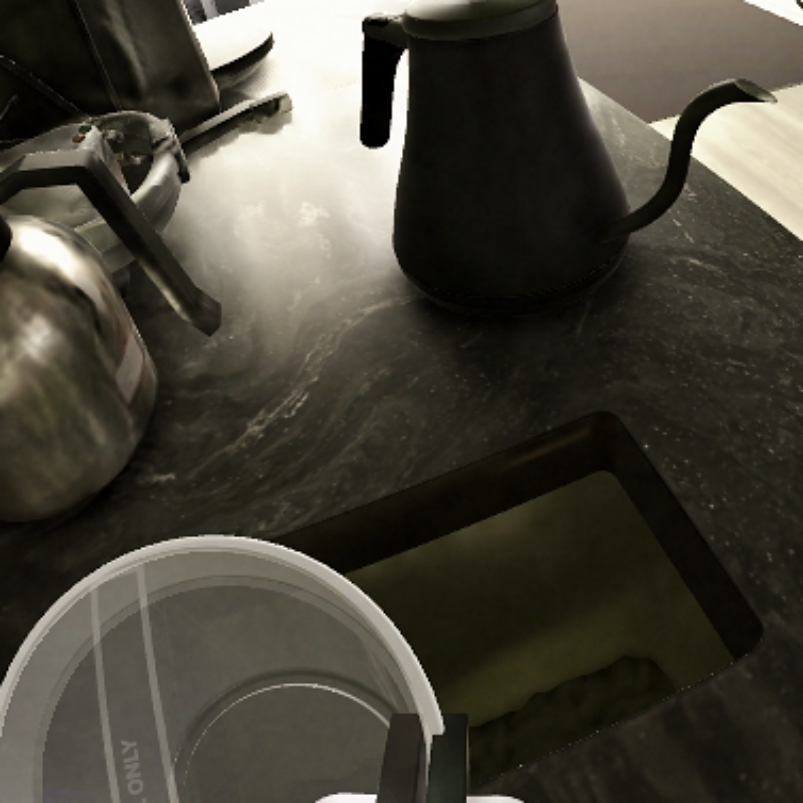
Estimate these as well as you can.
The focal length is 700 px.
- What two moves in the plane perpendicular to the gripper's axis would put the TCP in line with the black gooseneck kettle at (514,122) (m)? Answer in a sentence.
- It's 0.031 m right and 0.193 m up in the gripper's frame.
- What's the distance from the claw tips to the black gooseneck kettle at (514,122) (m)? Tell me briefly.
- It measures 0.287 m.
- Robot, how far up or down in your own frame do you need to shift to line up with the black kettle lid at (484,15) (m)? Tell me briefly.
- 0.240 m up.
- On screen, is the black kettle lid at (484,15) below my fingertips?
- No.
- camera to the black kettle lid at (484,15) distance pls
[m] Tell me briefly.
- It's roughly 0.309 m from the lens.
